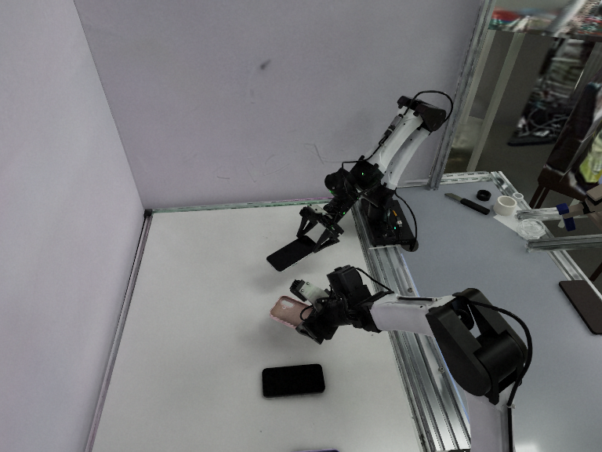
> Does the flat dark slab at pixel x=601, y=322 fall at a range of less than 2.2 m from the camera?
yep
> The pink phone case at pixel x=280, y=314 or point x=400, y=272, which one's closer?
The closer one is the pink phone case at pixel x=280, y=314.
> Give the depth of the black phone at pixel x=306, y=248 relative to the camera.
Around 1.153 m.
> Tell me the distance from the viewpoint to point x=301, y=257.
Somewhere near 1.128 m.
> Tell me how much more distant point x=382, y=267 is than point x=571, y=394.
Point x=382, y=267 is 0.267 m farther back.
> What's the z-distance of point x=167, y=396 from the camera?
Roughly 0.936 m.
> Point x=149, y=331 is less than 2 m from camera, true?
yep
